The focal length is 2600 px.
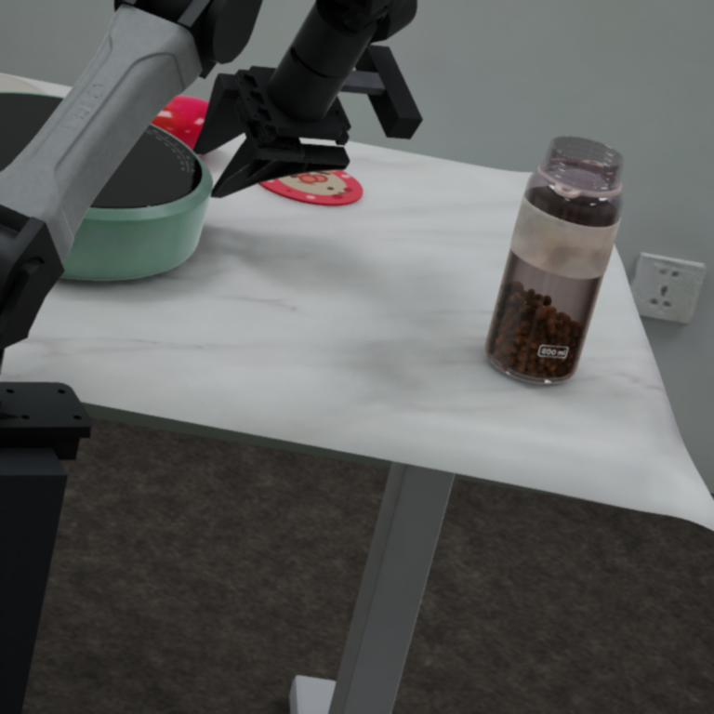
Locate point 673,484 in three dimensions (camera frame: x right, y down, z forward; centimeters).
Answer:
(25.4, 10.3, 208.9)

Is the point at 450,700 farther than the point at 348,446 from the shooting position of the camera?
Yes

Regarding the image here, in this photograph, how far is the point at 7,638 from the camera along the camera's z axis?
191.6cm

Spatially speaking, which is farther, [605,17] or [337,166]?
[605,17]

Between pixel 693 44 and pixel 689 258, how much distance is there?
0.305 metres

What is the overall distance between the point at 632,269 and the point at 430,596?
1.791ft

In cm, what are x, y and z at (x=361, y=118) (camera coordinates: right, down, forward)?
(0.5, -31.2, 340.1)

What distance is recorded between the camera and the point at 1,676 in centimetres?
193.0

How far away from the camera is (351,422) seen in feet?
6.763

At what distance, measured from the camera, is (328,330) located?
2.192 meters

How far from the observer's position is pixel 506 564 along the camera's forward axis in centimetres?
343.5

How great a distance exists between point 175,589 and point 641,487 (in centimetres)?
121.2

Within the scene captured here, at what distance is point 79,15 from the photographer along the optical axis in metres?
3.319

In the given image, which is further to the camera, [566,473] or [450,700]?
[450,700]

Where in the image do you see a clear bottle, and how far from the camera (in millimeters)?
[519,346], 2167 millimeters

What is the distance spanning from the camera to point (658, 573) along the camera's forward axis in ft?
11.509

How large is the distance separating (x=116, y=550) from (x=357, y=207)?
3.025ft

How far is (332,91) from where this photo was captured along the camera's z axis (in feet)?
7.326
